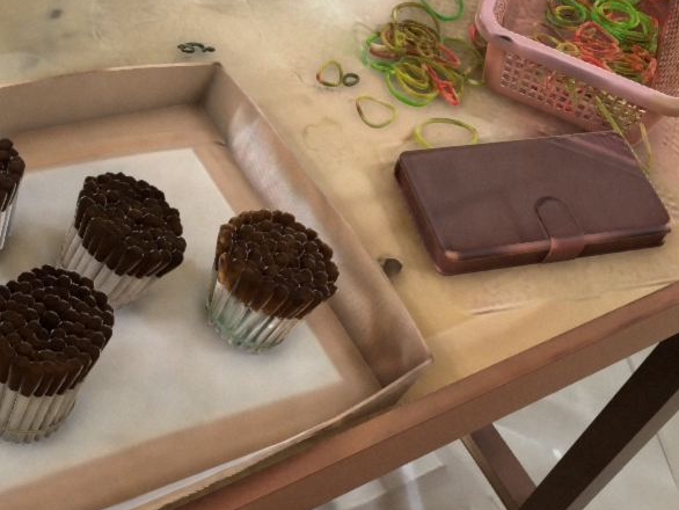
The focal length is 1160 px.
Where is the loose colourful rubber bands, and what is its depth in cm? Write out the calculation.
Position in the image: (445, 66)
Opposite edges: (382, 26), (461, 95)
Apparent size = sqrt((461 - 382)^2 + (95 - 26)^2) = 105 px
Real size: about 7.6 cm
Distance = focal length * real size / apparent size = 1160 * 7.6 / 105 = 84.0 cm
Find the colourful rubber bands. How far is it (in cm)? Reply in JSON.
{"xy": [586, 50], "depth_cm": 87.0}
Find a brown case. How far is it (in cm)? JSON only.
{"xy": [517, 198], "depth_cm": 75.3}
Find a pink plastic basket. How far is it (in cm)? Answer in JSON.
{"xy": [528, 8], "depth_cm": 89.3}
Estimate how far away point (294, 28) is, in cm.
82.3
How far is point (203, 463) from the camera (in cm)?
59.5
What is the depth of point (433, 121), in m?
0.802
